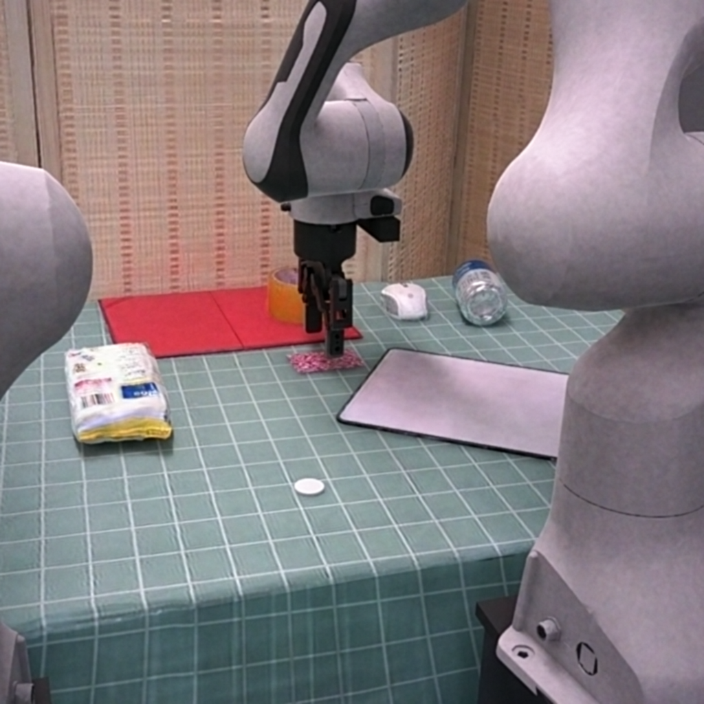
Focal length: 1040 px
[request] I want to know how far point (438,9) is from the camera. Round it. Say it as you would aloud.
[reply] ninety-three centimetres
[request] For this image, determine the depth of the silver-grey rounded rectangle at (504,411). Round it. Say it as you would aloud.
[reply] one hundred seventeen centimetres
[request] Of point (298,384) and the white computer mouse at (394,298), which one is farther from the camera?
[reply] the white computer mouse at (394,298)
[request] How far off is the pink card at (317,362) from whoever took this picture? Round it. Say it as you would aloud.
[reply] one hundred twenty-nine centimetres
